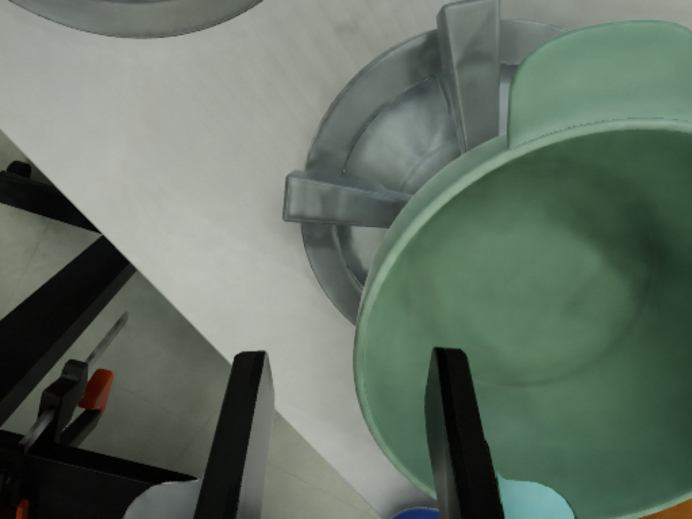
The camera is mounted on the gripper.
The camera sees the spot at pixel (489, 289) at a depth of 16.2 cm.
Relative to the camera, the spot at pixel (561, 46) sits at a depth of 9.3 cm.
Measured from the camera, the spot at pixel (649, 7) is 16.1 cm away.
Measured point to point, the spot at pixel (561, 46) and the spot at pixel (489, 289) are 8.7 cm apart.
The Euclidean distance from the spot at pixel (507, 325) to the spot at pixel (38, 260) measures 128.4 cm.
